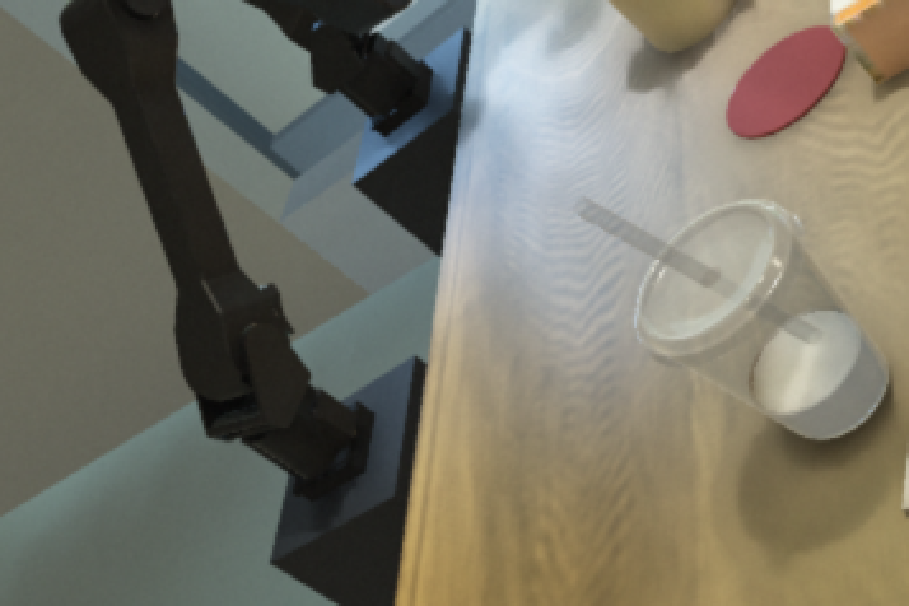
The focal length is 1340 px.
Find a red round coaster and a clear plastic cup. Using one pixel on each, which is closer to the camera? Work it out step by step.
Red round coaster: pixel (795, 92), depth ≈ 86.1 cm
Clear plastic cup: pixel (844, 385), depth ≈ 64.9 cm
Compare the depths: 64.9 < 86.1
Closer to the camera: clear plastic cup
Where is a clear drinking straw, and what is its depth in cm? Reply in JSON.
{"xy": [632, 232], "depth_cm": 60.9}
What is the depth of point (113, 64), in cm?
96.0
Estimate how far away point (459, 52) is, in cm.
132.8
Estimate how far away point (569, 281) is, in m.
0.94
